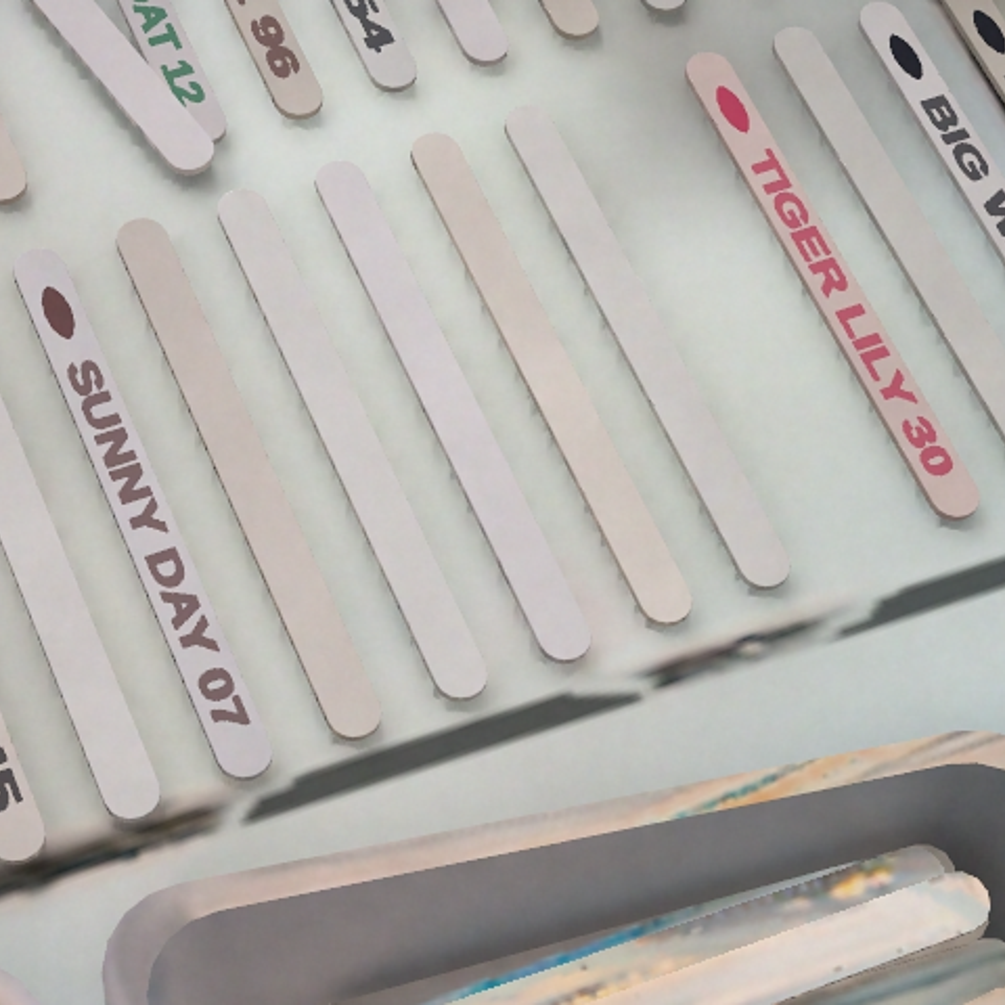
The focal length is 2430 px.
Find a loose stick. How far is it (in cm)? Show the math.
Location: (415, 583)
Edges: (328, 456), (376, 433)
Apparent size = sqrt((376 - 328)^2 + (456 - 433)^2) = 53 px
Physical size: about 1.0 cm
Depth = focal length * physical size / apparent size = 2430 * 1.0 / 53 = 45.8 cm
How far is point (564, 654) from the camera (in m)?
0.432
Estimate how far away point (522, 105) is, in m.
0.486
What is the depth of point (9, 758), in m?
0.411
